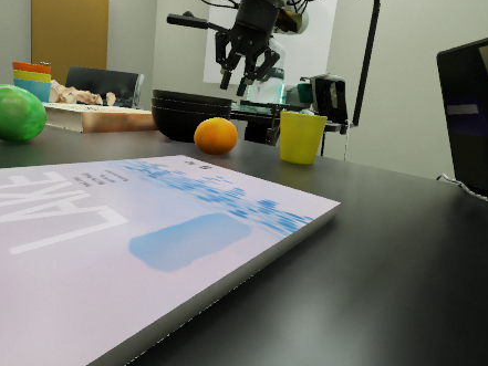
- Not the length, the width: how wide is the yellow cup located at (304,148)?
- 6.4 cm
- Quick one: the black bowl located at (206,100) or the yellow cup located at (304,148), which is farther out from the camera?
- the black bowl
